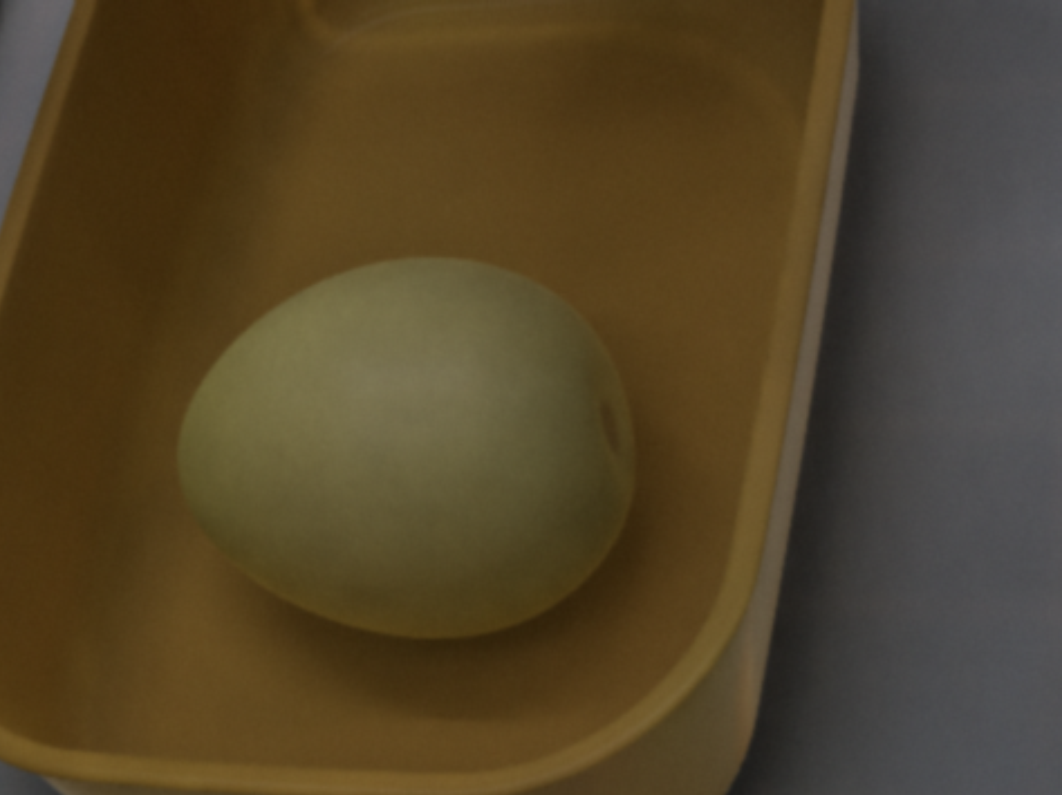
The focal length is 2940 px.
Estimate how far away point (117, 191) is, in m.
0.613
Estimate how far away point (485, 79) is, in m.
0.650
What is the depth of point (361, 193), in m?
0.644
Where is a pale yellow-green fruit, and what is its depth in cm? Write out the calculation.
Location: (359, 489)
Edge pixels: (177, 447), (634, 447)
Apparent size = 634 − 177 = 457 px
Real size ≈ 8.5 cm
Depth = focal length × real size ÷ apparent size = 2940 × 8.5 ÷ 457 = 54.7 cm
